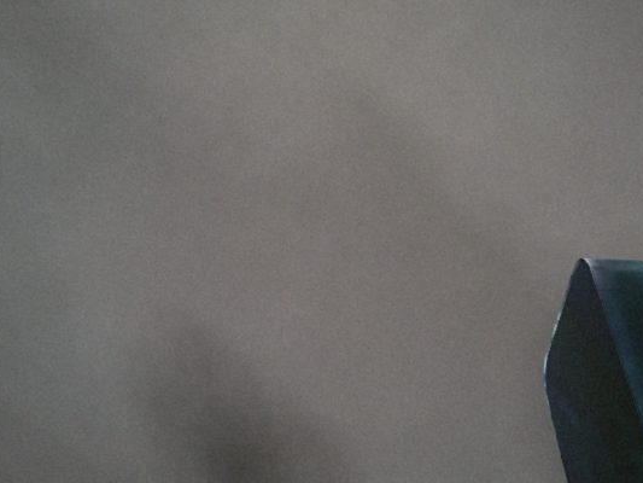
In this image, is the point at (430, 280) over 30 cm away from the camera? Return a boolean.
false

Is the point at (539, 467) less than 9.6 cm away from where the picture was taken? Return a boolean.
false

I'm wondering how far the point at (389, 425) is from the point at (539, 467). (in cm)
2.6 cm

Work out how far the point at (389, 425) is from the camera's viewpoint. (in cm)
14.4 cm

The point at (319, 50) is how far from the point at (229, 38) (cm)?
1.6 cm

From the camera, how far is the point at (428, 138) (cm)?
14.8 cm

Depth estimate for the point at (229, 38), please. (in cm)
15.1 cm

Estimate the camera's range to the point at (586, 89). (in cm)
14.9 cm

